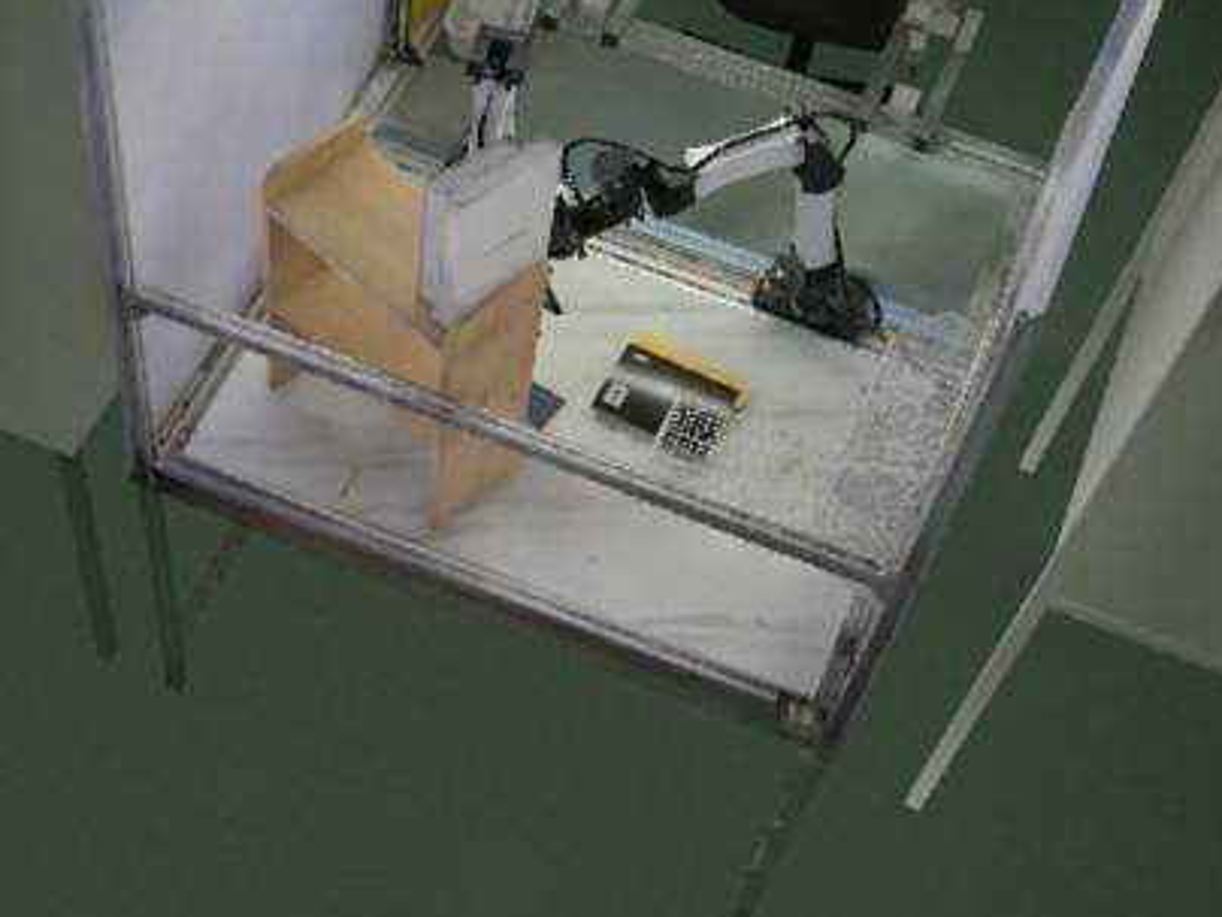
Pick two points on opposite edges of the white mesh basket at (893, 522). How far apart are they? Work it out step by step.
Actual size ≈ 15.1 cm
Opposite edges: (853, 406), (943, 443)
Apparent size = √((943 - 853)² + (443 - 406)²) = 97 px
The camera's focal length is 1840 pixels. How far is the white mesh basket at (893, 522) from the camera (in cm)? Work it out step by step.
Distance = focal length · actual size / apparent size = 1840 · 15.1 / 97 = 286.4 cm
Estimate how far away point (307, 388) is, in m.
3.079
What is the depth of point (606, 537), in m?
2.968
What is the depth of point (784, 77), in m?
3.532
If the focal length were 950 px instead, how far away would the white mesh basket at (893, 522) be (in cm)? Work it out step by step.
Distance = focal length · actual size / apparent size = 950 · 15.1 / 97 = 147.9 cm
